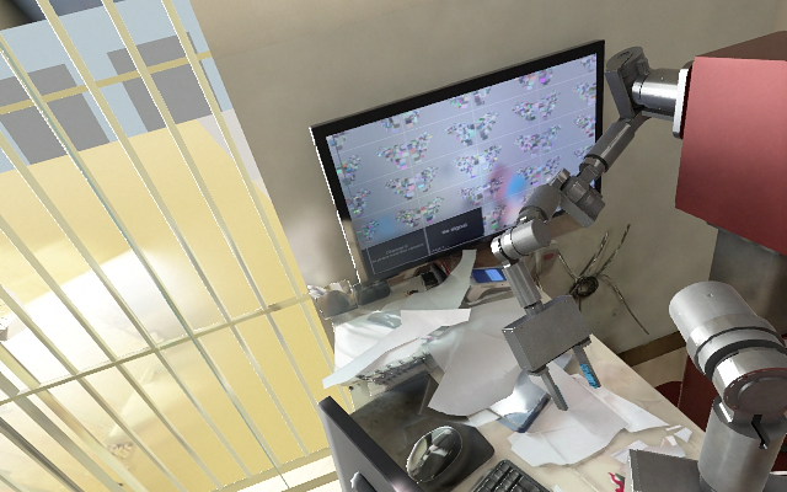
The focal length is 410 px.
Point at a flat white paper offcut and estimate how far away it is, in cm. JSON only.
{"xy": [555, 431], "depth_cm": 73.5}
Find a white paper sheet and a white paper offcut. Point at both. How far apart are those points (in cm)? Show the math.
White paper sheet: at (485, 361), depth ≈ 87.5 cm
White paper offcut: at (397, 337), depth ≈ 97.9 cm
Offset across the image ≈ 18.8 cm
Depth offset = 97.9 - 87.5 = 10.4 cm
Total distance = √(offset across the image² + depth offset²) = √(18.8² + 10.4²) = 21.5 cm
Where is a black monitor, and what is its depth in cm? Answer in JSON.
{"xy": [346, 445], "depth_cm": 44.6}
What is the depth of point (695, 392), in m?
0.965
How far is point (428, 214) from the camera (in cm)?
111.7
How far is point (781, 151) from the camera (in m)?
0.607
